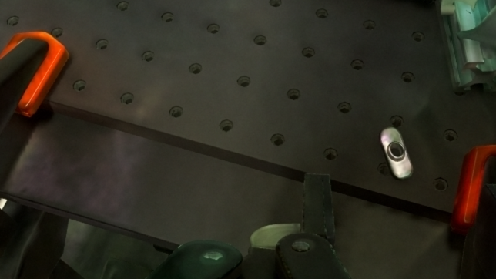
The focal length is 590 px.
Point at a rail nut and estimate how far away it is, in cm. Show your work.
Pixel: (388, 134)
Endpoints: (386, 127), (404, 180)
Apparent size = sqrt((404 - 386)^2 + (180 - 127)^2) = 56 px
Actual size ≈ 2.7 cm
Distance from the camera = focal length * actual size / apparent size = 590 * 2.7 / 56 = 28.4 cm
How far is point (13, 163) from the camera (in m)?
0.283
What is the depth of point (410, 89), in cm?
28.6
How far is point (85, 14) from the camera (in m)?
0.308
